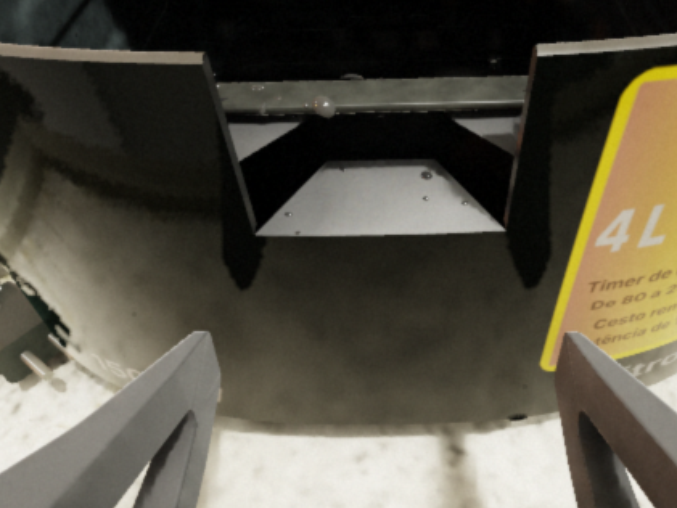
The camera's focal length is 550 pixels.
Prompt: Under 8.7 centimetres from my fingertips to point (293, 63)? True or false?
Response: false

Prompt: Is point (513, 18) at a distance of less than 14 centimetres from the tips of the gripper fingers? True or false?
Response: false

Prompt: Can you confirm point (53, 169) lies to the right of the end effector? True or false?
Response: false

